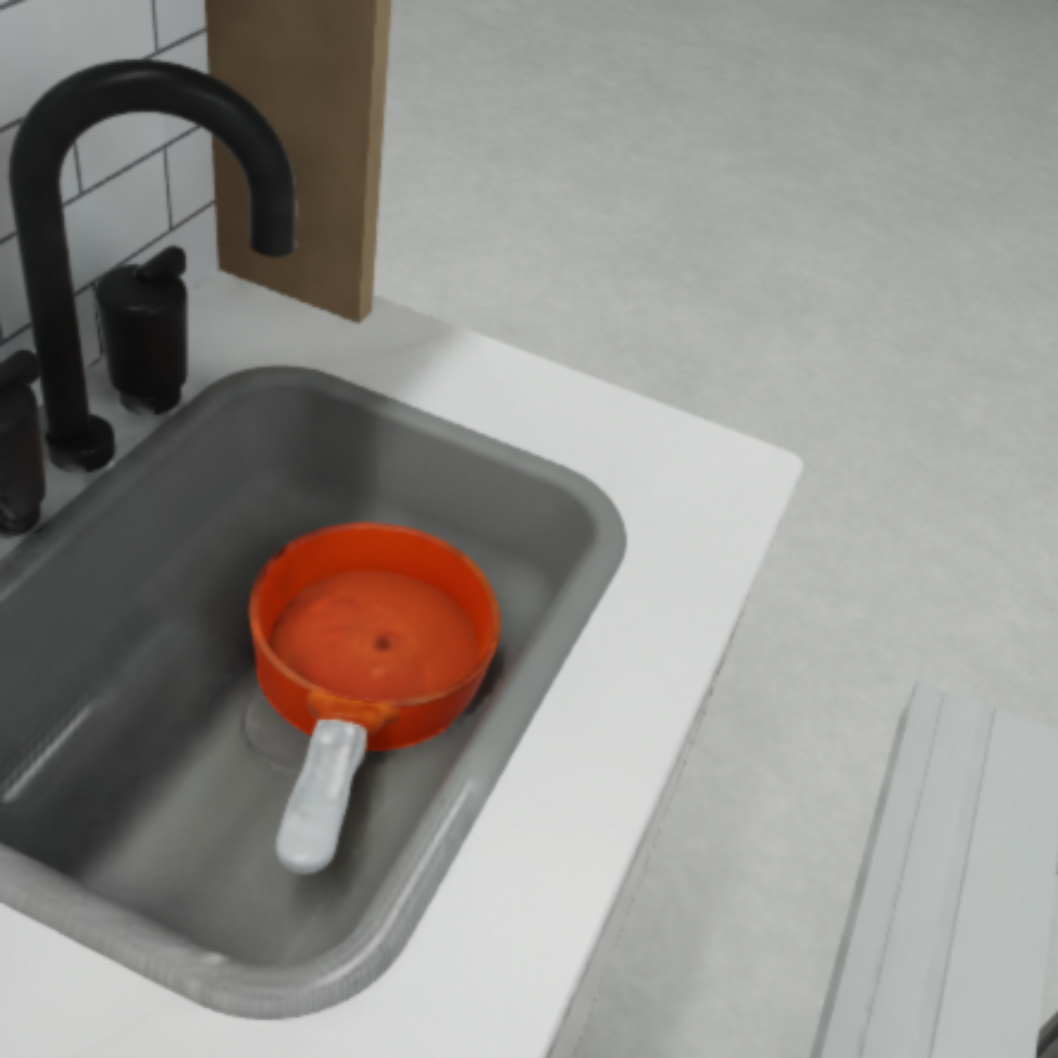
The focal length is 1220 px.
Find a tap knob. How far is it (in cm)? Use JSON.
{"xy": [132, 353], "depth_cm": 44.5}
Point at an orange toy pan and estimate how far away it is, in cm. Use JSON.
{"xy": [372, 608], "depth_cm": 47.2}
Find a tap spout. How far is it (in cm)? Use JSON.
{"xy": [58, 132], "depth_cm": 36.1}
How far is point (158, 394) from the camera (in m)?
0.461
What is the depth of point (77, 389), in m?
0.426
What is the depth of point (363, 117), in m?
0.472
